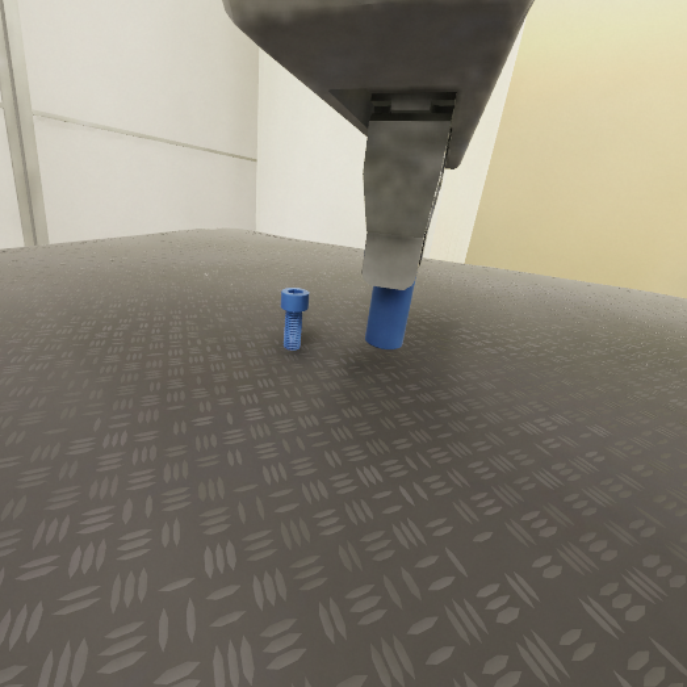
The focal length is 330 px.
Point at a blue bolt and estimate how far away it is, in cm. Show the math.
Location: (290, 302)
Endpoints: (295, 287), (295, 350)
Span in pixels = 350 − 287 = 63 px
Physical span ≈ 2.9 cm
Distance = focal length × physical span ÷ span in pixels = 330 × 2.9 ÷ 63 = 15.2 cm
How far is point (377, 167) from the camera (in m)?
0.09
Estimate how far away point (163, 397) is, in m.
0.12
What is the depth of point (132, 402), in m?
0.11
